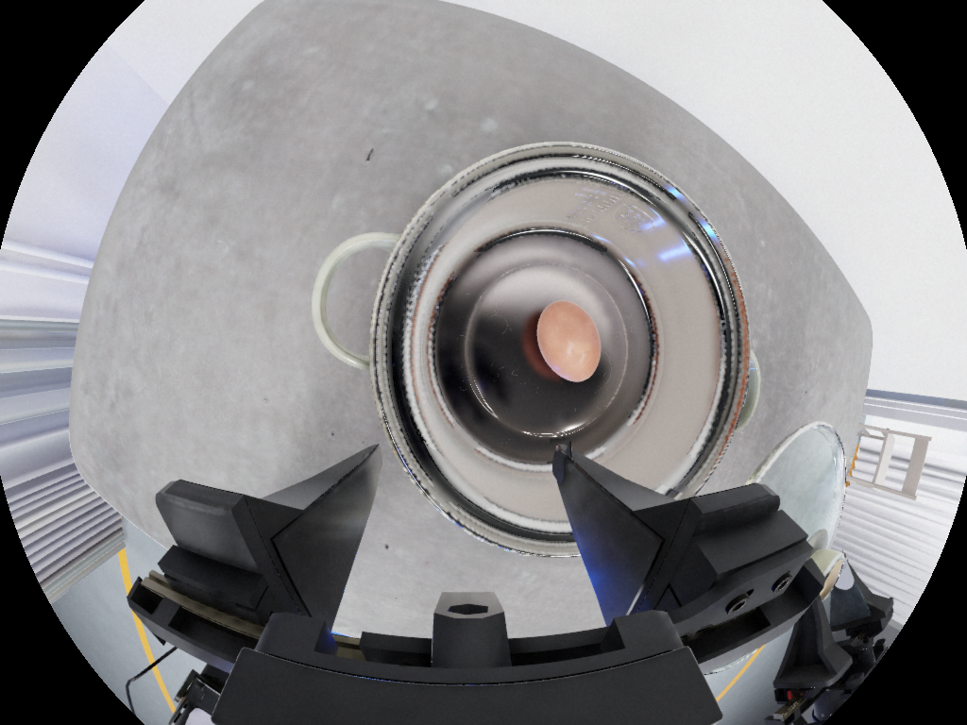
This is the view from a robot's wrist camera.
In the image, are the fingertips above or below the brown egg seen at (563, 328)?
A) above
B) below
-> B
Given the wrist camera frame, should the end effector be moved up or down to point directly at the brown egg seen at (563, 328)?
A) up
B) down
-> A
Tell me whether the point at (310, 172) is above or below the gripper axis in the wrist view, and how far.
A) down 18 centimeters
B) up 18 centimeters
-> B
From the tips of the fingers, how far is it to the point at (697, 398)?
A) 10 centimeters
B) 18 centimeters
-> B
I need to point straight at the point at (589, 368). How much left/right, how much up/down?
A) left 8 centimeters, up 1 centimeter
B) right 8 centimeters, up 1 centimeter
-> B
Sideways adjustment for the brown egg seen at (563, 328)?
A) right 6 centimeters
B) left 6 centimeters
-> A
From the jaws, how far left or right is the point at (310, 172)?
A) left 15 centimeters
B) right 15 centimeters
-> A
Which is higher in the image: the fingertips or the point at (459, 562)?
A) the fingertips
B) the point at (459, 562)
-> A
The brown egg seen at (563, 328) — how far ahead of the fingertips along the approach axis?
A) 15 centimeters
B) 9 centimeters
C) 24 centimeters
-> B
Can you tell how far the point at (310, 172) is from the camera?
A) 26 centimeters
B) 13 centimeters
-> A
